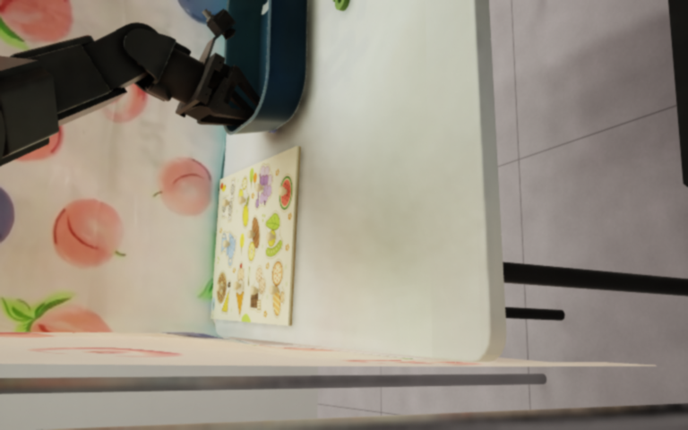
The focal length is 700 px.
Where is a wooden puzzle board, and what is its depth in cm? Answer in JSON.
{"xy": [281, 168], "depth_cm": 90.3}
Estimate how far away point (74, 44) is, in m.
0.787
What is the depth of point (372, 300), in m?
0.685
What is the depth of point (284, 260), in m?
0.866
